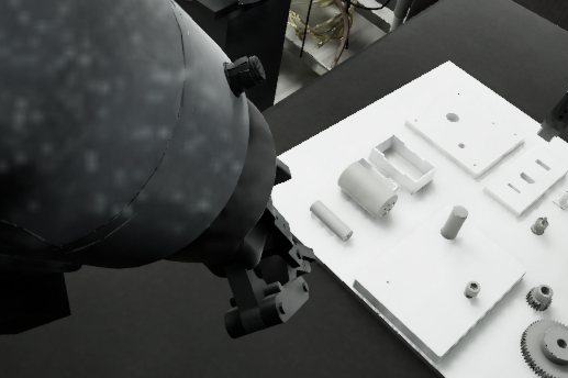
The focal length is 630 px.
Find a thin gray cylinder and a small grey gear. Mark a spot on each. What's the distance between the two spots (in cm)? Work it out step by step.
Thin gray cylinder: at (324, 215), depth ≈ 63.3 cm
Small grey gear: at (541, 295), depth ≈ 60.6 cm
Offset across the image ≈ 22.1 cm
Depth offset = 63.3 − 60.6 = 2.7 cm
Straight-line distance = √(offset across the image² + depth offset²) = √(22.1² + 2.7²) = 22.3 cm
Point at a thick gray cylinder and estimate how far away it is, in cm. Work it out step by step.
Location: (377, 190)
Opposite edges: (344, 171), (391, 210)
Apparent size = √((391 − 344)² + (210 − 171)²) = 61 px
Physical size ≈ 6.5 cm
Depth = focal length × physical size / apparent size = 630 × 6.5 / 61 = 67.1 cm
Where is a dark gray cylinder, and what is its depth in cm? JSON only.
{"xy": [455, 223], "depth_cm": 62.1}
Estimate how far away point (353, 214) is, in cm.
65.7
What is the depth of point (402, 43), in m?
0.89
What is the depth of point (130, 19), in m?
0.14
